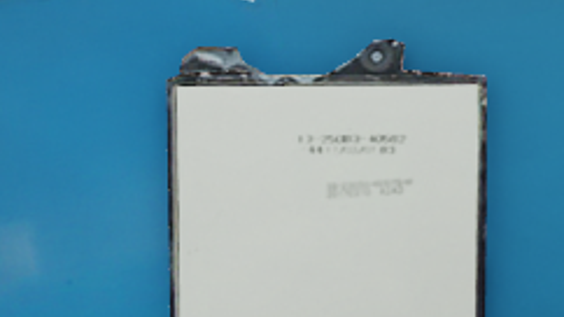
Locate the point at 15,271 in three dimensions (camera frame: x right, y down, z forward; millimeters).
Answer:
(-60, 25, 194)

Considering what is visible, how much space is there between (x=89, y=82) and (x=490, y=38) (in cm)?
8.9

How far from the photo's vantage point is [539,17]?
0.186m

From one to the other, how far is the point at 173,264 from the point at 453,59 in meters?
0.077

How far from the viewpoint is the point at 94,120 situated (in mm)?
189

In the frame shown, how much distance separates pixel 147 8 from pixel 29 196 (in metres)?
0.050

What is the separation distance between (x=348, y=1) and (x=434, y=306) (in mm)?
70

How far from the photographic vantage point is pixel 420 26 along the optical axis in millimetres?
186

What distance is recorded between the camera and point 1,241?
0.633 feet

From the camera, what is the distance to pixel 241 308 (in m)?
0.190

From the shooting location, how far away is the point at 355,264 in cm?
18.8

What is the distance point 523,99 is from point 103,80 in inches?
3.68

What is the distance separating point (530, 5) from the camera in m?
0.186

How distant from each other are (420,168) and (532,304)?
0.136 ft

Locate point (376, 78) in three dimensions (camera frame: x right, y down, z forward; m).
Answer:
(0.021, -0.018, 0.185)

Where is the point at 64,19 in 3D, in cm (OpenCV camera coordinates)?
(-4.8, -3.1, 18.7)

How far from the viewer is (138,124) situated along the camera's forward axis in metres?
0.190

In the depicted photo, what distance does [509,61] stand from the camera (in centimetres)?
18.7
